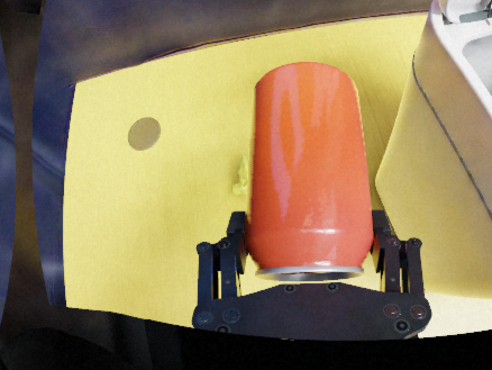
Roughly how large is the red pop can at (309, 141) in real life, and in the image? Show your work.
True size ≈ 12.2 cm
Edges: (309, 62), (309, 280)
Size in pixels = 280 - 62 = 218 px
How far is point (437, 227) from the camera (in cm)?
27.2
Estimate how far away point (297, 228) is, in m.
0.138
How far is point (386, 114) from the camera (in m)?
0.492
